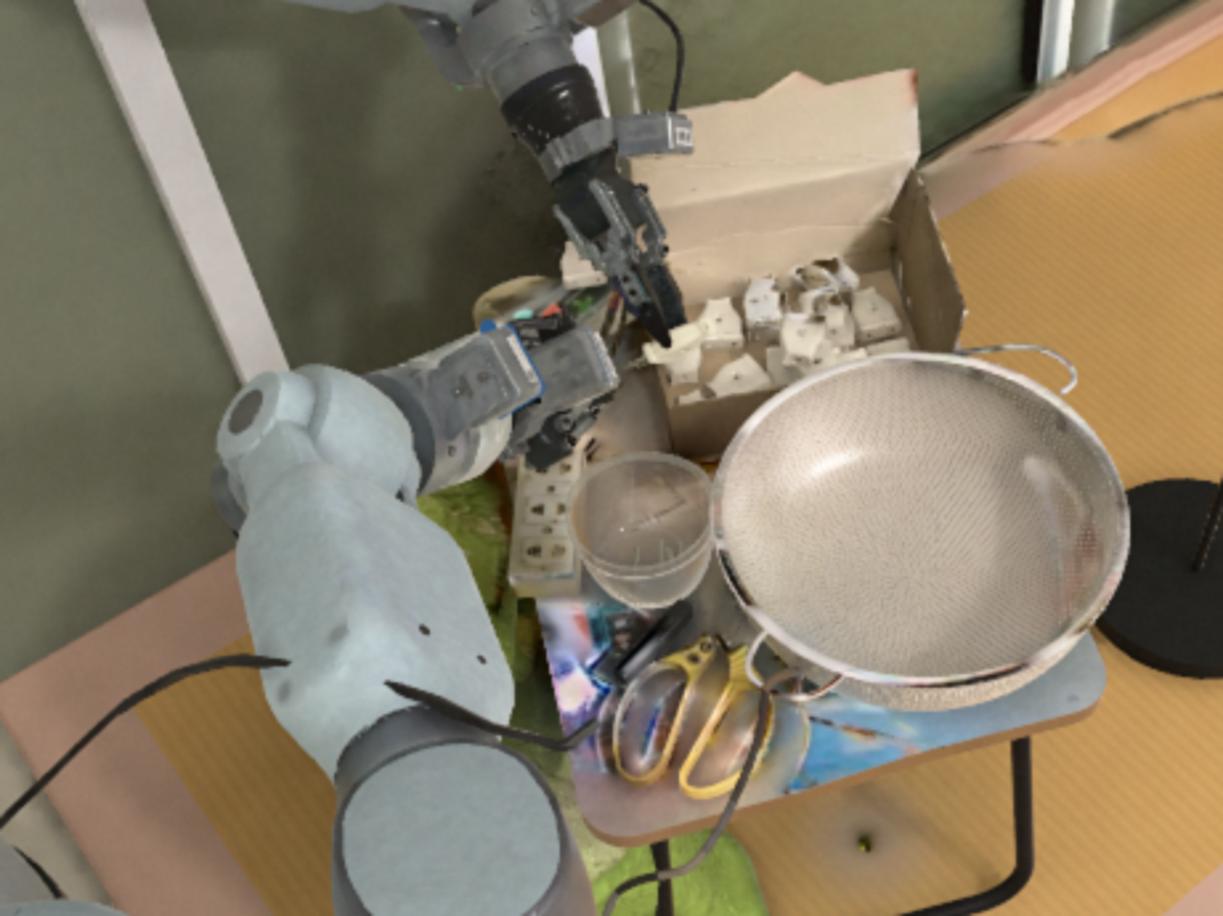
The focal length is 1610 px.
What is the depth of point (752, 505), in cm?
117.1
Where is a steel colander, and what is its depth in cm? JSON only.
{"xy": [863, 545], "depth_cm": 118.2}
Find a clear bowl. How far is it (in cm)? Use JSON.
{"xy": [603, 524], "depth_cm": 118.2}
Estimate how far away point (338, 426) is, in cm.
82.1
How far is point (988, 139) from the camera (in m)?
1.919
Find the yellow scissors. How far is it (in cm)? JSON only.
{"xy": [738, 625], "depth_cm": 114.5}
